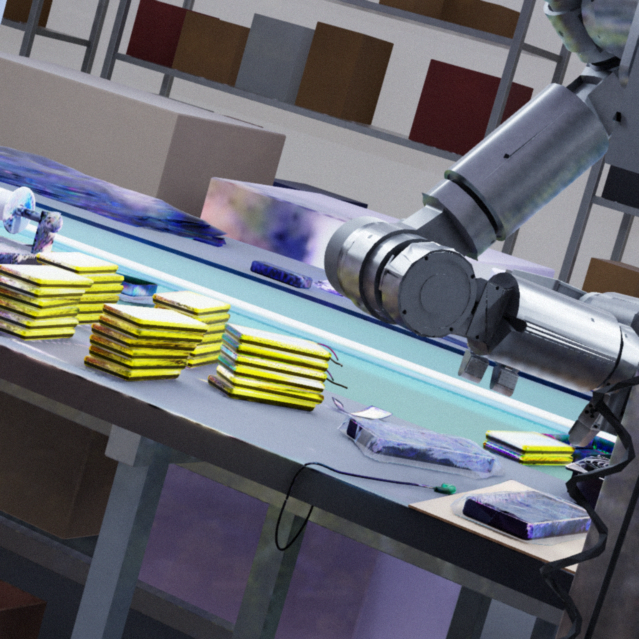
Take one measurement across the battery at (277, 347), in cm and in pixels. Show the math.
Real size ≈ 13.0 cm
Endpoints: (221, 336), (335, 360)
Apparent size = √((335 − 221)² + (360 − 336)²) = 116 px
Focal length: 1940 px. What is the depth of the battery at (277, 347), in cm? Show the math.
Depth = focal length × real size / apparent size = 1940 × 13.0 / 116 = 217.4 cm
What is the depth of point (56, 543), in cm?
341.8
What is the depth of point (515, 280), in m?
1.592
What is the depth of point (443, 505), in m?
1.873
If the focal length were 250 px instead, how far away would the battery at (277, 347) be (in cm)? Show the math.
Depth = focal length × real size / apparent size = 250 × 13.0 / 116 = 28.0 cm
